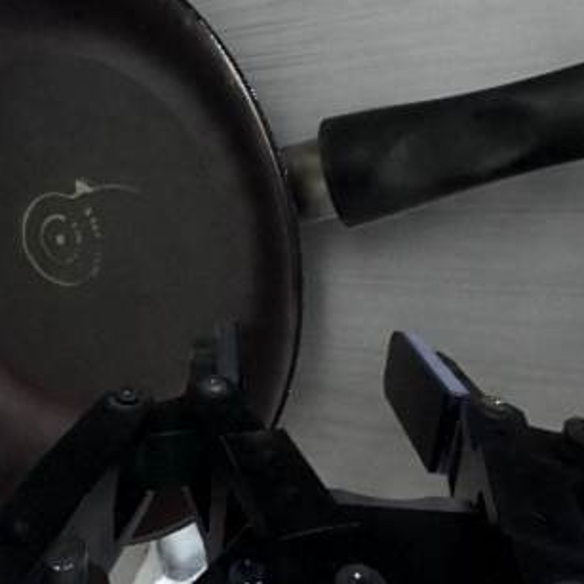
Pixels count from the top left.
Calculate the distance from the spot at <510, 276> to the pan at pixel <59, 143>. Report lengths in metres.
0.23 m
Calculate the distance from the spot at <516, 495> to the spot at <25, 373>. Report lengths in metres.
0.32 m
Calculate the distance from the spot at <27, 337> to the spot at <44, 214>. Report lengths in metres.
0.08 m
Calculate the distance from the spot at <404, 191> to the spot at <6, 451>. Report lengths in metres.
0.29 m
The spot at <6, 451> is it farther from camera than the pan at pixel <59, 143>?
yes
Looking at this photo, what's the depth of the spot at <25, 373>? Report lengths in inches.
13 in
